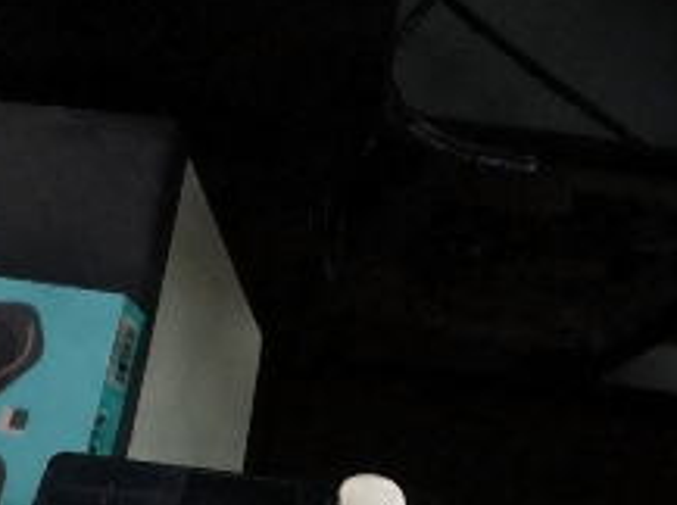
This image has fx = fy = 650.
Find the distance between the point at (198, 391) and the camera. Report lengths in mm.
592
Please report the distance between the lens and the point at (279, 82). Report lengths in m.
1.175
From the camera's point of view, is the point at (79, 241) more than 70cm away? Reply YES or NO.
NO
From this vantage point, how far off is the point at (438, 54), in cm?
29.3
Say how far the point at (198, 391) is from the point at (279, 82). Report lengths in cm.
71.4
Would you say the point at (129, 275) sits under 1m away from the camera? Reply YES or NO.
YES
